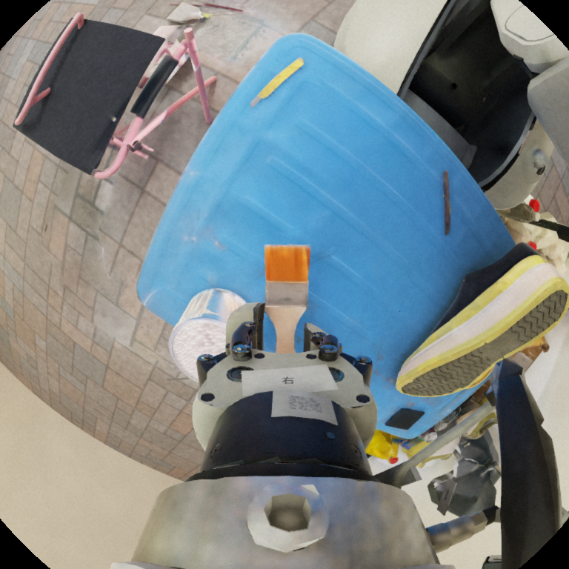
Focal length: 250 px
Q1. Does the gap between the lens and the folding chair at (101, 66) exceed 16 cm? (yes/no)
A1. Yes.

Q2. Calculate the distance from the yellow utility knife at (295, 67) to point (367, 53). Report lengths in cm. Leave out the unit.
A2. 25.0

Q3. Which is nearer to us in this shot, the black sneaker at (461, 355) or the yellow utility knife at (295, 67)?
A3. yellow utility knife

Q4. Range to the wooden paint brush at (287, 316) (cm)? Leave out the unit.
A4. 19.5

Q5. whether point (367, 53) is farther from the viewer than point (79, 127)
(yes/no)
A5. No.

